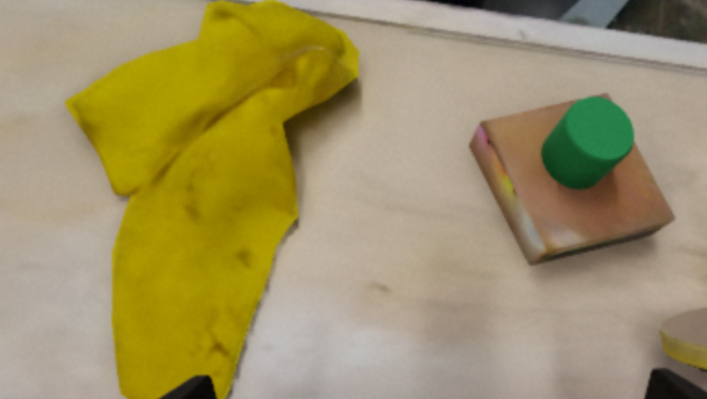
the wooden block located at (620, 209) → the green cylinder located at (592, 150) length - 3.5 cm
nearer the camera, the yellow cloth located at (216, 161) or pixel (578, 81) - the yellow cloth located at (216, 161)
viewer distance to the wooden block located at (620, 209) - 21.6 cm
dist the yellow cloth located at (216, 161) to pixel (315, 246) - 4.8 cm
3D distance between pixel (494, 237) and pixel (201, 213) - 11.7 cm
